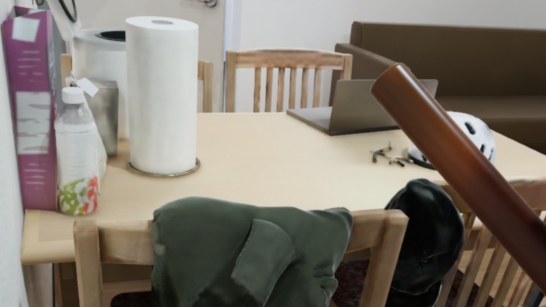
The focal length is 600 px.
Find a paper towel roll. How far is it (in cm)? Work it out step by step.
Pixel: (168, 81)
Endpoints: (161, 17), (161, 174)
Apparent size = 174 - 17 = 157 px
True size: about 31.7 cm
Distance from the camera = focal length * true size / apparent size = 600 * 31.7 / 157 = 121.1 cm
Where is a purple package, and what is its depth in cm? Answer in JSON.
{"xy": [26, 70], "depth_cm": 94.5}
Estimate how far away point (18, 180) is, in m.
1.013
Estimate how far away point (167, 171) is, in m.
1.219
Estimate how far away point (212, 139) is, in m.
1.473
